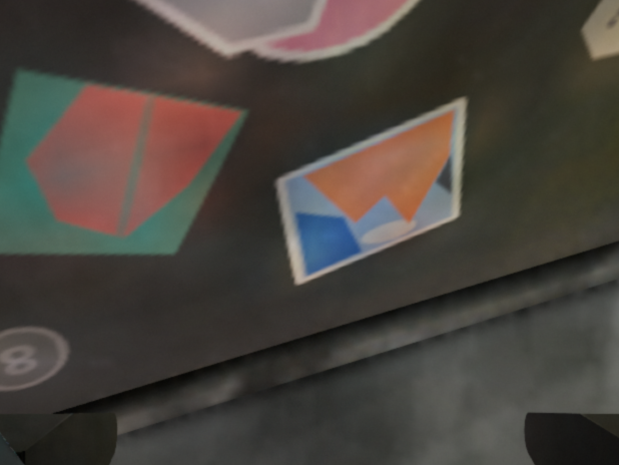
I'd like the distance from the camera to the spot at (594, 113). Answer in centimetres. Number only.
20.9
For the spot at (133, 103) and the spot at (6, 397), which is farther from the camera?
spot at (6, 397)
The spot at (248, 6) — depth? Answer in centimetres. Number only.
14.5
Between the spot at (120, 216) and the spot at (336, 314), what's closest to the camera?
spot at (120, 216)
What's the camera's distance to the spot at (417, 106)? Answer in centimetres. Number only.
18.2
Kindly provide the distance between the spot at (336, 314) and the spot at (6, 397). Answer in centimetres. Number only.
8.5
